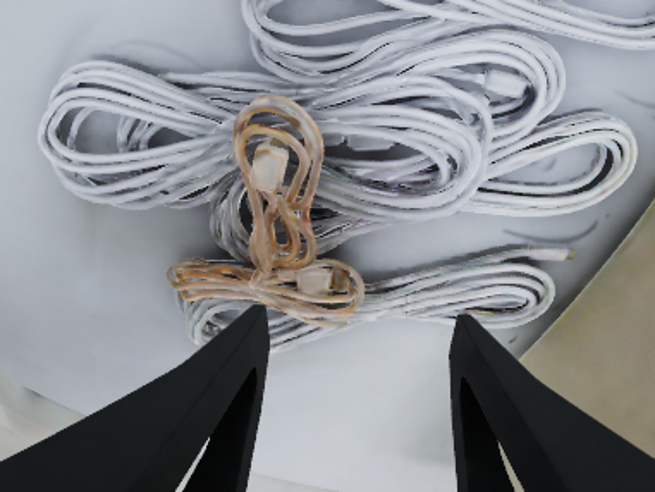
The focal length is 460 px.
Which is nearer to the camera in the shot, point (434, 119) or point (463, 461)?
point (463, 461)

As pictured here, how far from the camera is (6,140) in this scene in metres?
0.199

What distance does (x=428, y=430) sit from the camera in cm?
31.1

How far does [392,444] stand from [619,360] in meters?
0.193

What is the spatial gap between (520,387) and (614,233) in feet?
0.592

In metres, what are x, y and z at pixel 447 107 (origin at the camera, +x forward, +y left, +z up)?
(0.164, -0.045, 0.051)

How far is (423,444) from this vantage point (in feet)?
1.059

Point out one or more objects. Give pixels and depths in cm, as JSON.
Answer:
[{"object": "white cable hank", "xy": [630, 147], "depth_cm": 16.2}, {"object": "orange-beige cable", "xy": [262, 246], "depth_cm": 18.2}]

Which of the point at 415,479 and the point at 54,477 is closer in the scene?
the point at 54,477

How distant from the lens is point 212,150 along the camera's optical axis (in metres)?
0.168

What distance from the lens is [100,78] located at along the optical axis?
0.519ft

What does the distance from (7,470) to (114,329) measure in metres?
0.251

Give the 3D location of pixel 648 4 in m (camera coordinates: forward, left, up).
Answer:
(0.139, -0.133, 0.095)

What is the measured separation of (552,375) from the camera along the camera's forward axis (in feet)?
0.714

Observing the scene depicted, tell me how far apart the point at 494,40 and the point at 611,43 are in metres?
0.049

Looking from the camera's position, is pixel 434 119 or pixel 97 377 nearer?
pixel 434 119

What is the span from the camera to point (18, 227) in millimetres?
232

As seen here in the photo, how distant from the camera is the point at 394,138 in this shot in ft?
0.509
